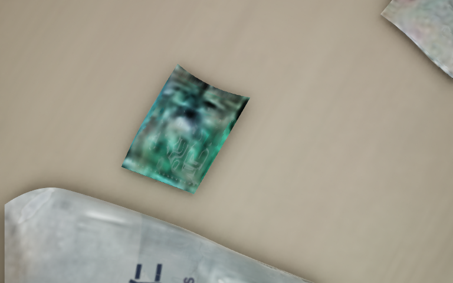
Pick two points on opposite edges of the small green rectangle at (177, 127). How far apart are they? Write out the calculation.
Real size ≈ 3.7 cm
Opposite edges: (148, 111), (219, 151)
Size in the image = sqrt((219 - 148)^2 + (151 - 111)^2) = 81 px
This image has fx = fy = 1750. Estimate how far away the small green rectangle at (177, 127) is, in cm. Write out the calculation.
Distance from the camera = focal length * real size / size in the image = 1750 * 3.7 / 81 = 79.9 cm
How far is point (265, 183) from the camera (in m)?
0.780
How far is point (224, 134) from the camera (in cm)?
78.0
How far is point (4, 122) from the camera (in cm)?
78.5
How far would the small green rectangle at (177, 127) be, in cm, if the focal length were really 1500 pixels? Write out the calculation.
Distance from the camera = focal length * real size / size in the image = 1500 * 3.7 / 81 = 68.5 cm
